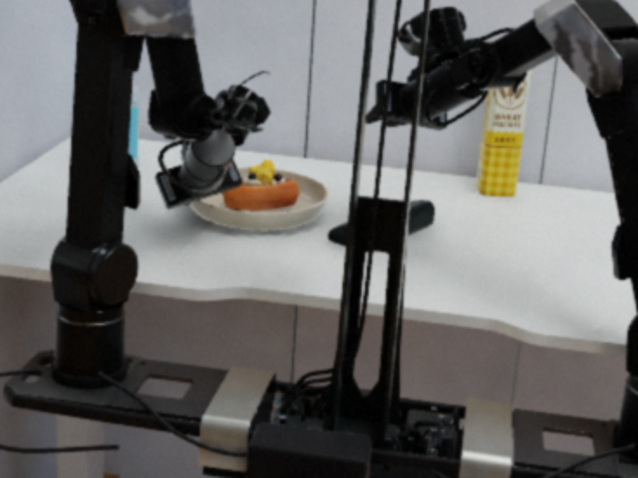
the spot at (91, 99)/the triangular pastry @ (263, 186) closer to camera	the spot at (91, 99)
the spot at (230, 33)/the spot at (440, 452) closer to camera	the spot at (440, 452)
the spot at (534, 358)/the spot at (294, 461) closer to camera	the spot at (294, 461)
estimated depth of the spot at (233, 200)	1.63 metres
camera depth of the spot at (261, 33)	1.87 metres
